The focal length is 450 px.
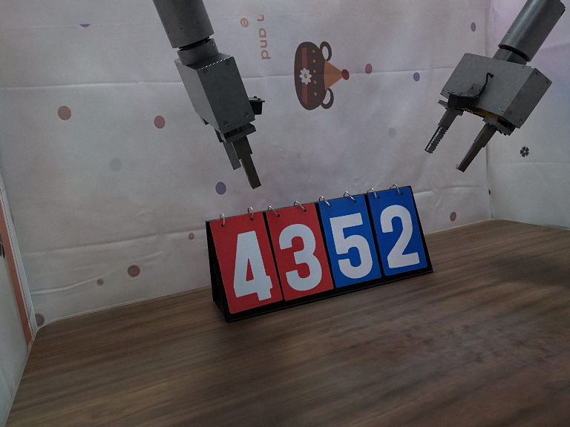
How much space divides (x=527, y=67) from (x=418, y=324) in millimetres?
376

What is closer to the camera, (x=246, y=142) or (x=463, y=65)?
(x=246, y=142)

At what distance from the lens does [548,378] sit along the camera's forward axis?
43.9cm

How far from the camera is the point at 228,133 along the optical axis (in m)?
0.51

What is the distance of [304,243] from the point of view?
70.7 cm

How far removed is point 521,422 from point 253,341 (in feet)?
1.04

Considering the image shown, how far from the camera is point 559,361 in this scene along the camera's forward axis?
465 millimetres

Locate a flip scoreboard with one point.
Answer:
(388, 247)

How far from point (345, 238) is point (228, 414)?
14.23 inches

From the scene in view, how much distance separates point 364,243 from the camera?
29.07 inches

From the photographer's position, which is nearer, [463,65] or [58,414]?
[58,414]

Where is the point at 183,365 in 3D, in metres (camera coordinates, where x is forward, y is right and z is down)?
(0.550, -0.123, 0.184)

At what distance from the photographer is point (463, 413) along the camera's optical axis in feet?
1.32

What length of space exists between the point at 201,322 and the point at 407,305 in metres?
0.30

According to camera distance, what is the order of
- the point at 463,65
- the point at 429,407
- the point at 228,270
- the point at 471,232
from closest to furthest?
the point at 429,407, the point at 228,270, the point at 463,65, the point at 471,232

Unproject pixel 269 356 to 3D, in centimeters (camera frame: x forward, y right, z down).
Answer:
(54.7, -1.9, 17.2)

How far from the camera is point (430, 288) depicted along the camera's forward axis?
2.294 ft

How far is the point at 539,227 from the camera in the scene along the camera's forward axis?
97.0 centimetres
